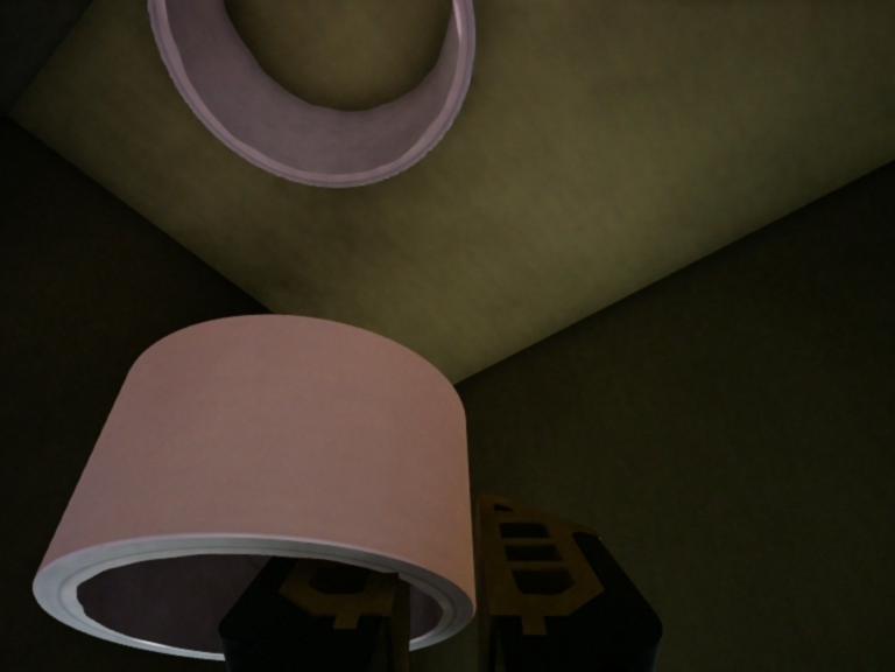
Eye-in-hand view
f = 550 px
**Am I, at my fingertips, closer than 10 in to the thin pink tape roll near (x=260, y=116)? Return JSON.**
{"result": true}

